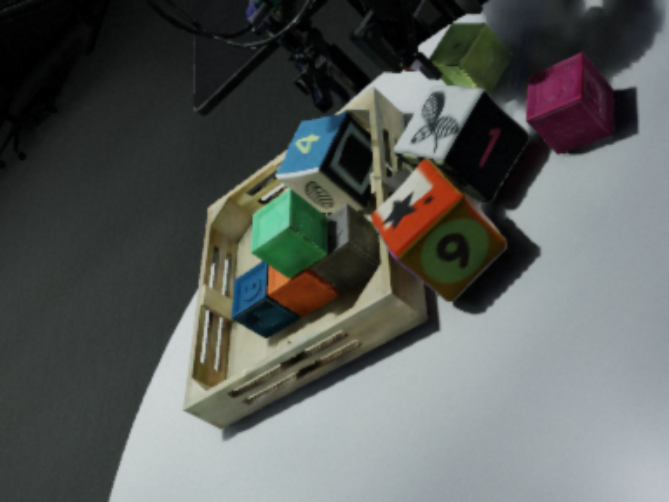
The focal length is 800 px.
How far into the scene is the dark blue block @ (x=248, y=290), counting from the camera? (Unit: centimetres) Use a full sentence.
Along the camera's viewing axis, the dark blue block @ (x=248, y=290) is 86.0cm out.

Give the depth of the green block @ (x=305, y=232) relative to the camera. (Unit: centimetres) Use a full sentence.
Relative to the camera, the green block @ (x=305, y=232) sits at a depth of 77.6cm.

Depth to the surface at (x=551, y=117), please. (Unit: centimetres) Use a full sentence.
The z-distance from the camera to the surface at (x=551, y=117) is 68.0cm.

Give me the depth of the magenta block @ (x=579, y=88). (Unit: centimetres) Use a full sentence.
In camera coordinates, the magenta block @ (x=579, y=88) has a depth of 65.9cm.

Work out which of the surface at (x=246, y=427) and the surface at (x=410, y=316) is closer to the camera. Use a full sentence.
Comparing how far the surface at (x=246, y=427) and the surface at (x=410, y=316) are from the camera, the nearer is the surface at (x=410, y=316).

